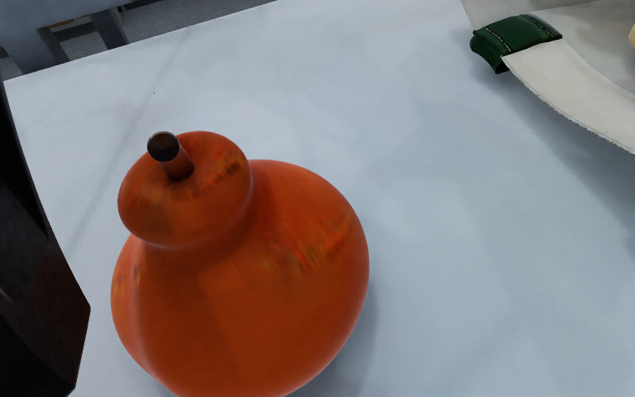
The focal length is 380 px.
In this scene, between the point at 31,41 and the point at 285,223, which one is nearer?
the point at 285,223

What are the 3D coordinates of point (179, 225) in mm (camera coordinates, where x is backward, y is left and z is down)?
(-85, 31, 6)

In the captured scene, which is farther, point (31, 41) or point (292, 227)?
point (31, 41)

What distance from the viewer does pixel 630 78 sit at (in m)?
0.177

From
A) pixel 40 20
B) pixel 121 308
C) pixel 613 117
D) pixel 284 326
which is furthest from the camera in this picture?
pixel 40 20

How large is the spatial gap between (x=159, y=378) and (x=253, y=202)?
51 mm

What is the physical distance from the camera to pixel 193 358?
91 mm

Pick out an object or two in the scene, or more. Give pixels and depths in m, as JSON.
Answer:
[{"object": "orange", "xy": [226, 312], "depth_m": 0.090}]

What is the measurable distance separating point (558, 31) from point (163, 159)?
0.232 meters

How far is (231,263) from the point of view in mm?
94

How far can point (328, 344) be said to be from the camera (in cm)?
9.8

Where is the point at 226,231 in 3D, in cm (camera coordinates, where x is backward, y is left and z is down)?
(-9.3, 2.2, 0.8)

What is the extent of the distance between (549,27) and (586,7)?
0.196 ft

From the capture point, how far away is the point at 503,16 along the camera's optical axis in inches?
9.60

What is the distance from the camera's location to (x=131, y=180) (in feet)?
0.305

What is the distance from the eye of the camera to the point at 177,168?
0.294ft

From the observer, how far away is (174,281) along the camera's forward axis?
0.094 meters
